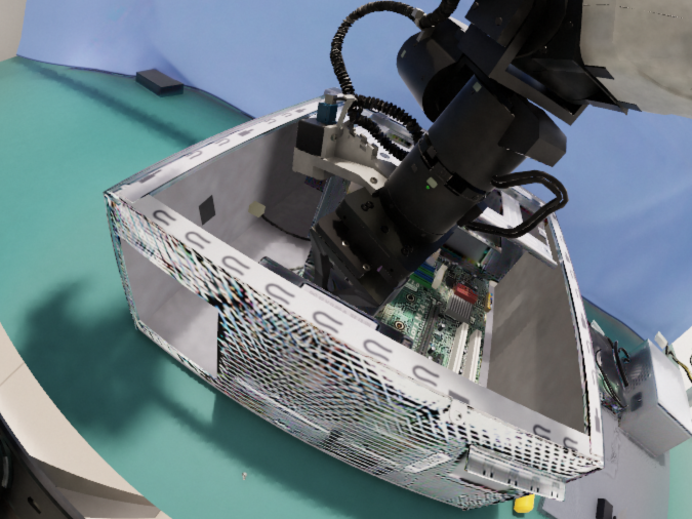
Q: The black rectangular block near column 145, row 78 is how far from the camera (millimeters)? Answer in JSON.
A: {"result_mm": 604}
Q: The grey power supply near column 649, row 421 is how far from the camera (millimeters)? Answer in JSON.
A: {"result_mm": 312}
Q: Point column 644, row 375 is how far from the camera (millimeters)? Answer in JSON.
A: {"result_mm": 359}
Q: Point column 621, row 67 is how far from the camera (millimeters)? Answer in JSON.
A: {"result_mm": 78}
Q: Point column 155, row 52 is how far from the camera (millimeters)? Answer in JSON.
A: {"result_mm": 620}
